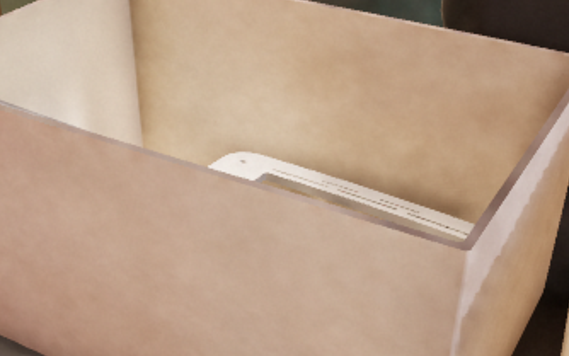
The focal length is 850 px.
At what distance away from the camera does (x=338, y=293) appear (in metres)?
0.174

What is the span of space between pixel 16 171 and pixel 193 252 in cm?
5.2

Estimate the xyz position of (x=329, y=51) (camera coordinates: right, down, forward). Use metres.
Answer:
(0.014, -0.039, 0.268)

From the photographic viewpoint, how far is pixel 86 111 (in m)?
0.294

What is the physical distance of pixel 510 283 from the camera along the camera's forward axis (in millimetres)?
206

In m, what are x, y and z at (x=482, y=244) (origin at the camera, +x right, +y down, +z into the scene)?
(0.038, 0.013, 0.163)

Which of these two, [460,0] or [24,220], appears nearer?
[24,220]

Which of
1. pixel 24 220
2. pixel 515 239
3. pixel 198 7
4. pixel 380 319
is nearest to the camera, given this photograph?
pixel 380 319

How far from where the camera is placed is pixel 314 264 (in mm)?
174

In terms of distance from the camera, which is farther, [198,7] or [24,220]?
[198,7]

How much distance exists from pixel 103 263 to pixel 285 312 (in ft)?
0.168

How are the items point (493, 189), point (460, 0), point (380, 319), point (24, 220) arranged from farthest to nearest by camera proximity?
point (460, 0), point (493, 189), point (24, 220), point (380, 319)

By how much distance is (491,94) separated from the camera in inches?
9.75

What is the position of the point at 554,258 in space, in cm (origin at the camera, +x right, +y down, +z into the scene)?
(9.1, 2.7, 28.7)

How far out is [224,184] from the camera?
17.6 centimetres

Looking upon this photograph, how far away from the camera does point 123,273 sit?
0.675ft

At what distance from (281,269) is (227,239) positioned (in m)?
0.014

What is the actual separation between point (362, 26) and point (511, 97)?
49 millimetres

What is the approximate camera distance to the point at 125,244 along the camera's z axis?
200 mm

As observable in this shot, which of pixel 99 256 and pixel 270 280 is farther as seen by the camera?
pixel 99 256

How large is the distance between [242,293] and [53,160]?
0.055m

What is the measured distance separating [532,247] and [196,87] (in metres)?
0.135

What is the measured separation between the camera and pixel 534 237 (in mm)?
219
